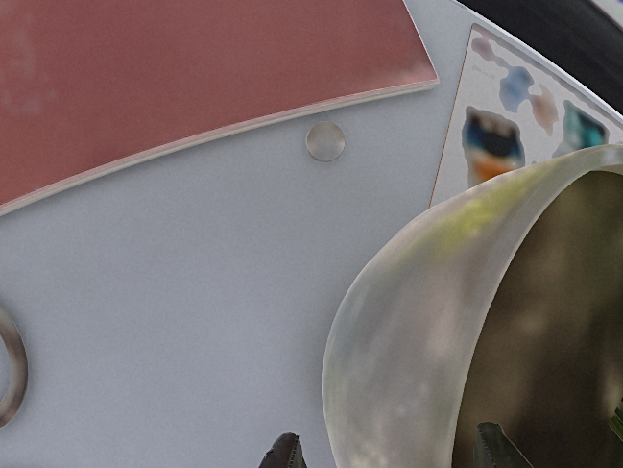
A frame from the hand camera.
Input: Does the small grey disc at pixel (328,134) fall at a range of less than 40 cm from the camera? (Y/N)
Output: Y
Input: Tell me the distance from the viewpoint to pixel (179,101).
Output: Maybe 21.1 cm.
Input: I'm trying to tell which is farther from the camera, pixel (558,254) or pixel (202,22).
Output: I'd go with pixel (202,22).
